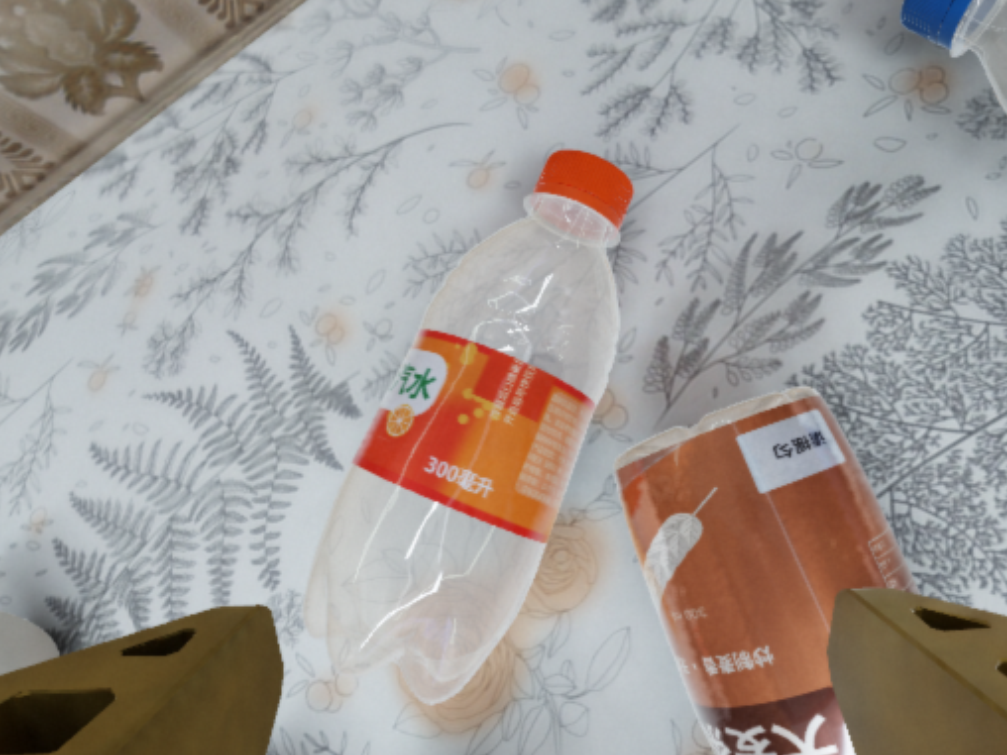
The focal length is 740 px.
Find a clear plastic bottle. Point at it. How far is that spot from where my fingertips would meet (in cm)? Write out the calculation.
Where the fingertips would meet: at (561, 625), depth: about 9.2 cm
Clear plastic bottle: at (439, 440), depth: about 18.6 cm
Forward = object depth - fingertip depth = 18.6 - 9.2 = 9.4 cm
Right of the fingertips: about -2.9 cm
Down from the fingertips: about -0.9 cm
Distance = sqrt(forward^2 + right^2 + down^2) = sqrt(9.4^2 + (-2.9)^2 + (-0.9)^2) = 9.9 cm
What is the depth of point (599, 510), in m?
0.226
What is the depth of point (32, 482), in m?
0.294
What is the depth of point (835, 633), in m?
0.090
